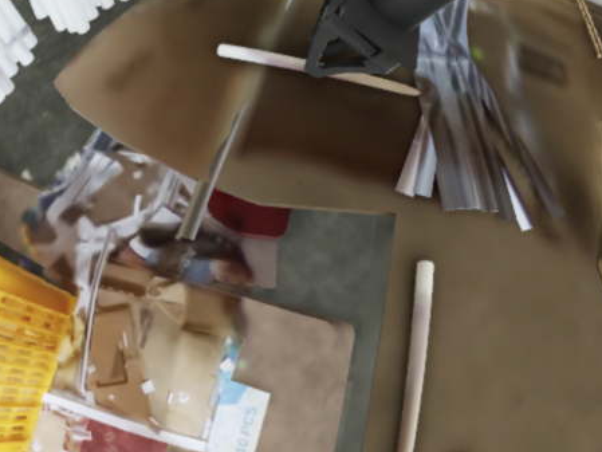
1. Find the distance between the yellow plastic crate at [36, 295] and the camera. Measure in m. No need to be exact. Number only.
0.50
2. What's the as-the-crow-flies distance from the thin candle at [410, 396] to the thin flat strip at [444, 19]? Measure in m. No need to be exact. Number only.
0.37
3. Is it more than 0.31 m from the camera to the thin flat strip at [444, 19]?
Yes.
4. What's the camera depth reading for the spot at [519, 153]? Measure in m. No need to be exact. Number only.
0.32
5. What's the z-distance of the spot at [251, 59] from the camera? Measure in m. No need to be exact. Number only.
0.35
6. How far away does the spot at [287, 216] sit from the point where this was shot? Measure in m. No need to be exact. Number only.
0.62
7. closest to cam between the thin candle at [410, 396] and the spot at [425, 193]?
thin candle at [410, 396]
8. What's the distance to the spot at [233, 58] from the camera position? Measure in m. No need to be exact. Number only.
0.36
